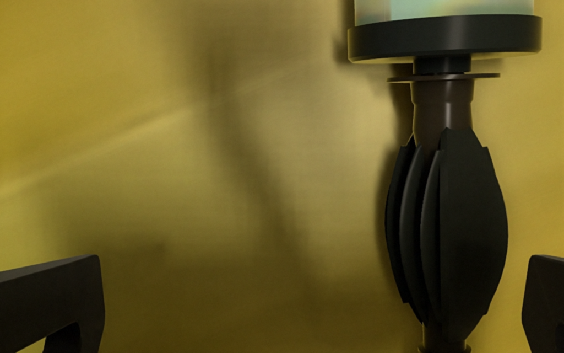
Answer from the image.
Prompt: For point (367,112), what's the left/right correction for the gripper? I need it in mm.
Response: Right: 22 mm.

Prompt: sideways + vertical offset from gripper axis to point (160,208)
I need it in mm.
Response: Left: 46 mm and down: 22 mm.

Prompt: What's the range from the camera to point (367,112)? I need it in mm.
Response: 213 mm.

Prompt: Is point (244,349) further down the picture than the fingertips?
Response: Yes.

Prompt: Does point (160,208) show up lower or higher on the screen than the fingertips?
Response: Higher.

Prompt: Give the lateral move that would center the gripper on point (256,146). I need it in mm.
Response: Left: 14 mm.

